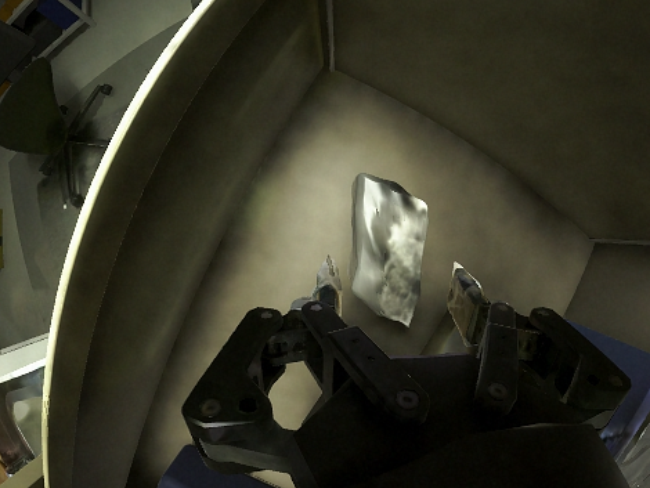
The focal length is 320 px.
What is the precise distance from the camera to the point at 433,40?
0.491ft

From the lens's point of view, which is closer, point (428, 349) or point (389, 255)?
point (389, 255)

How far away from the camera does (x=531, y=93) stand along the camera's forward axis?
13.9 centimetres

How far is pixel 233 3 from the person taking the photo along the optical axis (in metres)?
0.098

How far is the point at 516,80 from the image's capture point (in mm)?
139

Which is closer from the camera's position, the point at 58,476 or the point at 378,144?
the point at 58,476

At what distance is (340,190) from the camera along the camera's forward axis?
255mm

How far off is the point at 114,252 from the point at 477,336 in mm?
167

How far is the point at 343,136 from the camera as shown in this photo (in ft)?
0.831

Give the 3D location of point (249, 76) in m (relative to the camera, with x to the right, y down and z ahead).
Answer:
(-0.042, -0.092, 0.154)

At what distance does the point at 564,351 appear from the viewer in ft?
0.293

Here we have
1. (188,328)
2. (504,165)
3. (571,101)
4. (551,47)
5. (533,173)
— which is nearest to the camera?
(551,47)

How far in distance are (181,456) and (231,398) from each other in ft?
0.871

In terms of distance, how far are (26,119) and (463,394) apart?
1649mm

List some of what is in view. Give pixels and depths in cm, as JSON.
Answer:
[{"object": "small white packet", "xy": [386, 205], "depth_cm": 17.9}, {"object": "chair", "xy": [38, 115], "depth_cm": 85.0}]

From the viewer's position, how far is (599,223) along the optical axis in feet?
0.680

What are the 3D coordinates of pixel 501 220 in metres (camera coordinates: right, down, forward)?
(0.156, -0.021, 0.249)

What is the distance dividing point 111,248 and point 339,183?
18.2cm
